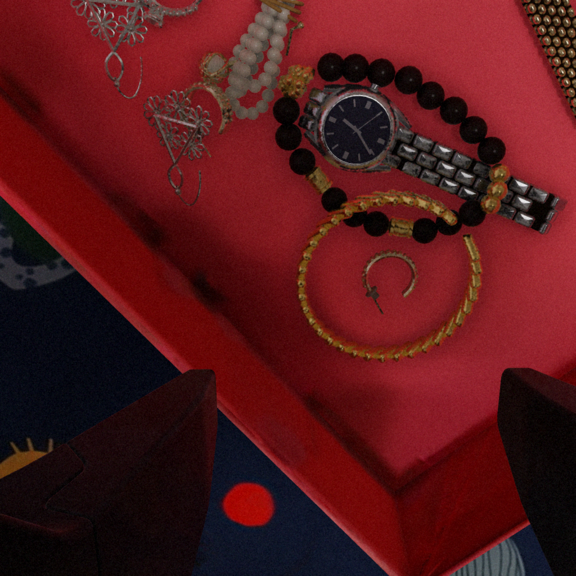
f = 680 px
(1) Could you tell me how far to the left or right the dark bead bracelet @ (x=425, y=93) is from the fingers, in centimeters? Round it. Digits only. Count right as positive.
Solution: 3
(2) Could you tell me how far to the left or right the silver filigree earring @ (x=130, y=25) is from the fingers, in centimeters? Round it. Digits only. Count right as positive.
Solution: -6
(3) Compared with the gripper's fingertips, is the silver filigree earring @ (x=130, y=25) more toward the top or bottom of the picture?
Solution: Top
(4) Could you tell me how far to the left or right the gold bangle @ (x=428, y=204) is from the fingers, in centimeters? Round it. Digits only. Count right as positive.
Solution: 3
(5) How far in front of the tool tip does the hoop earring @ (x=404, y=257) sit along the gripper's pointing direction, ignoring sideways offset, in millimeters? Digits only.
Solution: 110
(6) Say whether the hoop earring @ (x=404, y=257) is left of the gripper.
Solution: No
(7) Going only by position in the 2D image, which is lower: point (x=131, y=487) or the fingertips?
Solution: Point (x=131, y=487)
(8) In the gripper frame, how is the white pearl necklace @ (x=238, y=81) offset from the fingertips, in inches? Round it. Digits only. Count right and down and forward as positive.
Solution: -1, -2, 4
